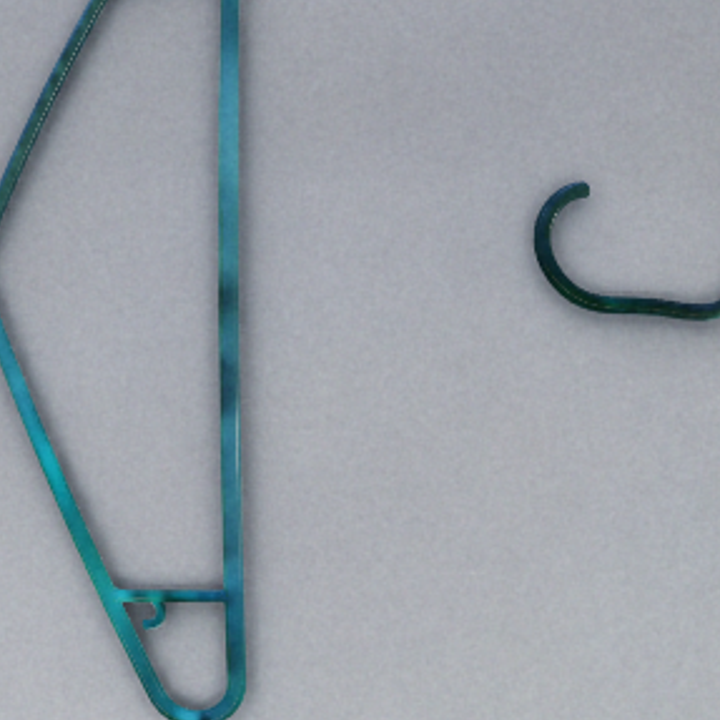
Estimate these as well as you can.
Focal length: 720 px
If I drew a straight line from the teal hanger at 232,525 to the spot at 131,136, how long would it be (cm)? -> 18 centimeters
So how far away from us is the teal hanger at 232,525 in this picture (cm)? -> 29 centimeters
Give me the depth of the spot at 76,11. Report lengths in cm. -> 31 centimeters
